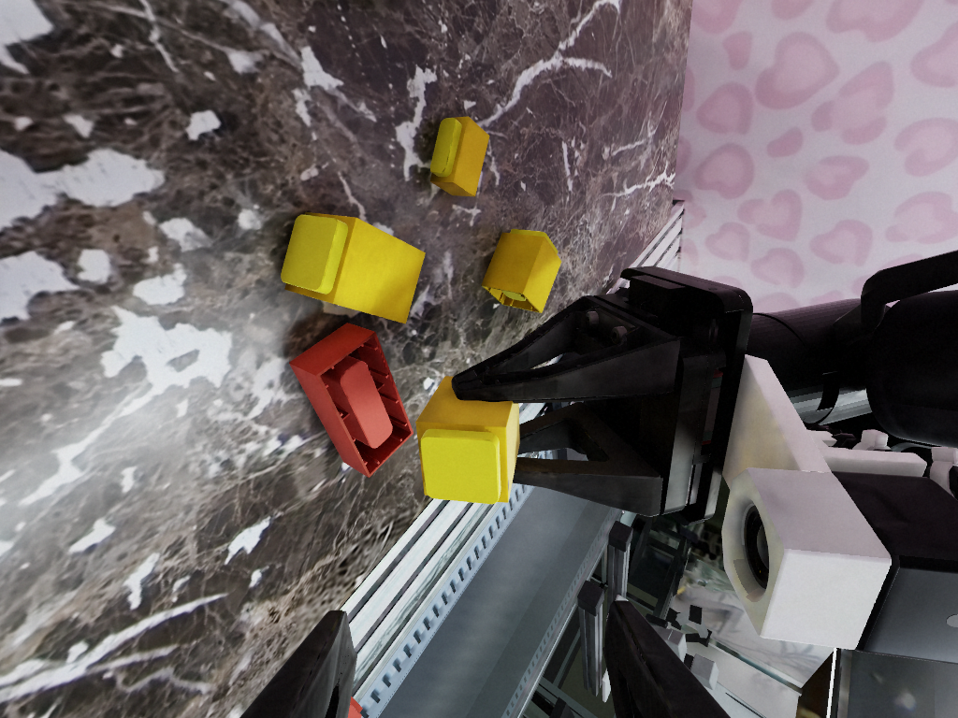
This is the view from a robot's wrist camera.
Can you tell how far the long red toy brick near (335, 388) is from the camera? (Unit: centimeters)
The depth is 18.5 cm.
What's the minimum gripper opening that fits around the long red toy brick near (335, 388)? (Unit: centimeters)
Looks like 3.6 cm.
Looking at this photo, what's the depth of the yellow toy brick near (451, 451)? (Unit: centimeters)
Its depth is about 14.5 cm.
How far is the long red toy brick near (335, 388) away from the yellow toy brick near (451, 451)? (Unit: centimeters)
Somewhere around 6.8 cm.
